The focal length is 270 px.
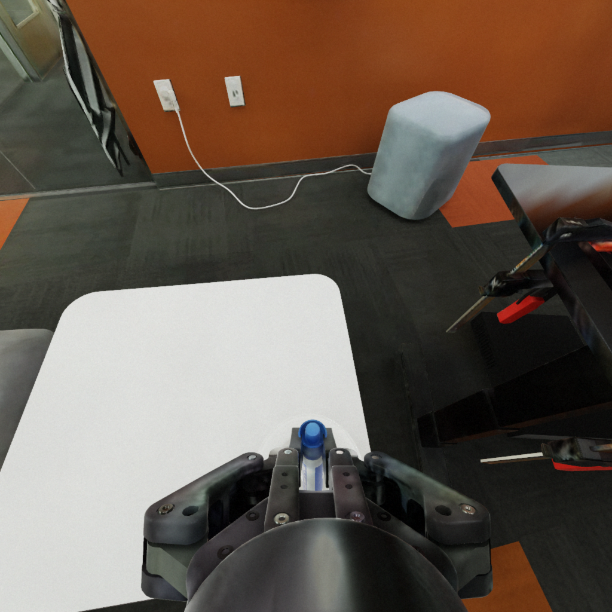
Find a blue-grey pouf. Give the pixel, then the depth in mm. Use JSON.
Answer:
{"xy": [405, 165], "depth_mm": 1251}

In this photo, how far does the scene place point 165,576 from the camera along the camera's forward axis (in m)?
0.092

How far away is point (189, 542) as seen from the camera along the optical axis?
94 millimetres

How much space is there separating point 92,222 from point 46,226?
0.743 ft

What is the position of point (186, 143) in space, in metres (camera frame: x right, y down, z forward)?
(-0.622, -0.846, 1.385)

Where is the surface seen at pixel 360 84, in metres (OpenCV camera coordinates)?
(0.274, -1.120, 1.343)

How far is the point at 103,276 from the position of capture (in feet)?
4.003

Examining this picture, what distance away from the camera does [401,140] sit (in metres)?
1.205

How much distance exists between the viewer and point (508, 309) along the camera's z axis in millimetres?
444

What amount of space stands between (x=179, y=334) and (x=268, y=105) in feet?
4.679

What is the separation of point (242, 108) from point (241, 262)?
2.555 ft

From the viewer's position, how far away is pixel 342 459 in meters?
0.138

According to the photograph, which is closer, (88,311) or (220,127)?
(88,311)

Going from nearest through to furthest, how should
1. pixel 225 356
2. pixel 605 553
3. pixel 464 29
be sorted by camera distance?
pixel 225 356
pixel 605 553
pixel 464 29

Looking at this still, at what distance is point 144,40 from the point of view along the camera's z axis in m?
1.072

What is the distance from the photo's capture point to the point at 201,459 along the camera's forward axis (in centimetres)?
29.7

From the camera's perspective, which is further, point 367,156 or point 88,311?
point 367,156

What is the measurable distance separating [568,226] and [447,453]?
82.9 cm
